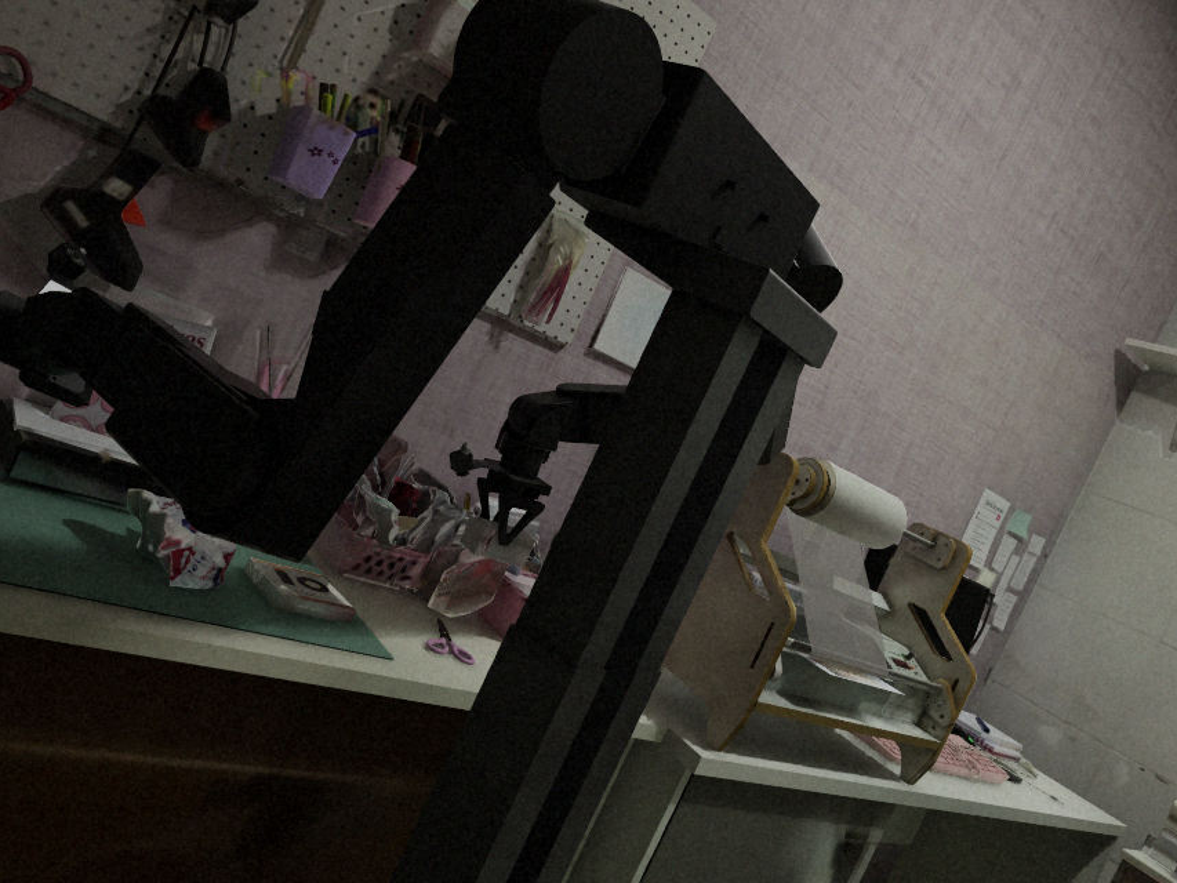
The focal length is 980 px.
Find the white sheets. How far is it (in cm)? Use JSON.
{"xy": [37, 418], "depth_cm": 121.7}
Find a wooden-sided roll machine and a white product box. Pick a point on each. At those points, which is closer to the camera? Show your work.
Wooden-sided roll machine: at (730, 639), depth ≈ 143.2 cm
White product box: at (298, 591), depth ≈ 118.2 cm
Compare the depths: 118.2 < 143.2
Answer: white product box
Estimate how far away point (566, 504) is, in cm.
180.7
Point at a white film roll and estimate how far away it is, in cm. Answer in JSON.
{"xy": [834, 500], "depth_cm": 153.9}
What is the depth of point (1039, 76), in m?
2.194
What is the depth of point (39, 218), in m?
1.217
